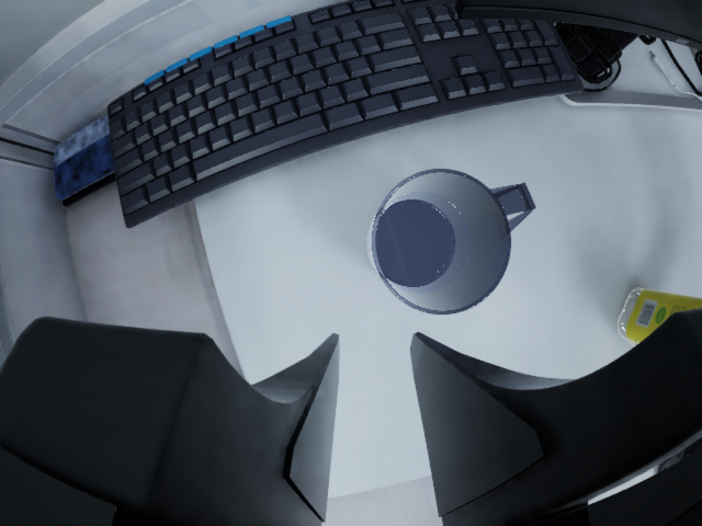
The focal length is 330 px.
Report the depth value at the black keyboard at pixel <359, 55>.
230 millimeters
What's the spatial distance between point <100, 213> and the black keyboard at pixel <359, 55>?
326 millimeters
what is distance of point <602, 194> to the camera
255 millimeters
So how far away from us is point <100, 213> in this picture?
310 millimeters
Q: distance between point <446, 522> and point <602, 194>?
315 millimeters
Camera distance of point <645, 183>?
254 millimeters
